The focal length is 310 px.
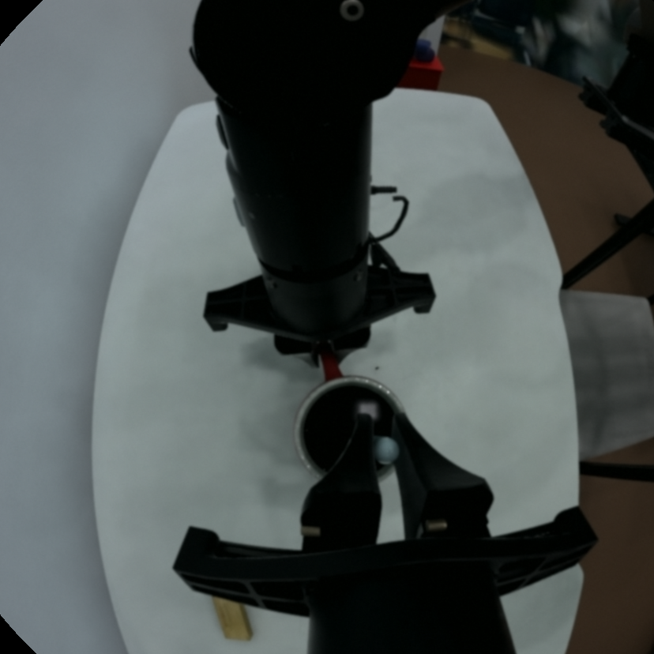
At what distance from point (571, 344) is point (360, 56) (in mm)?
828

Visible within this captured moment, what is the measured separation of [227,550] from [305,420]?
14.6cm

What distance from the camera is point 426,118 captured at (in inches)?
16.02

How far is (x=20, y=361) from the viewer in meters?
0.21

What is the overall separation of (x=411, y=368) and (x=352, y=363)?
58 mm

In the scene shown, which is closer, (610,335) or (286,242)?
(286,242)

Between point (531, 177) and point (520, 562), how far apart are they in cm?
190.6

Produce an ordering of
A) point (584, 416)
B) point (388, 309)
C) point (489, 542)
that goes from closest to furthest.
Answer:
1. point (489, 542)
2. point (388, 309)
3. point (584, 416)

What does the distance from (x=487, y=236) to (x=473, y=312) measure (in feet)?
0.35

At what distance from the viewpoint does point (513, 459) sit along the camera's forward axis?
0.26 metres

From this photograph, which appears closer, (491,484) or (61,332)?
(491,484)

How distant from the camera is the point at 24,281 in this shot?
0.21 metres

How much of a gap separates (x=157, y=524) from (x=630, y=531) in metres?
1.89

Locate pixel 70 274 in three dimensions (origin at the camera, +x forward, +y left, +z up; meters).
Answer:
(0.288, 0.318, 0.065)

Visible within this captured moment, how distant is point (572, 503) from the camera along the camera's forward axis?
0.23 metres

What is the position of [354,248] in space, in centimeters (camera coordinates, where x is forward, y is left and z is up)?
(12.7, -1.1, 3.3)

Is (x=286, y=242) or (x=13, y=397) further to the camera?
(x=13, y=397)

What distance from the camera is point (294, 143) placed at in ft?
0.26

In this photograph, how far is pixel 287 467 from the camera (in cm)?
26.9

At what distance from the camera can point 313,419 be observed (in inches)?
8.98

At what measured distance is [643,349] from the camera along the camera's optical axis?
1.912ft

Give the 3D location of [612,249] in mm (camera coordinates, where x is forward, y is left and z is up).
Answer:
(467, -636, 178)

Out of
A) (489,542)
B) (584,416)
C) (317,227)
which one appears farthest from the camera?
(584,416)
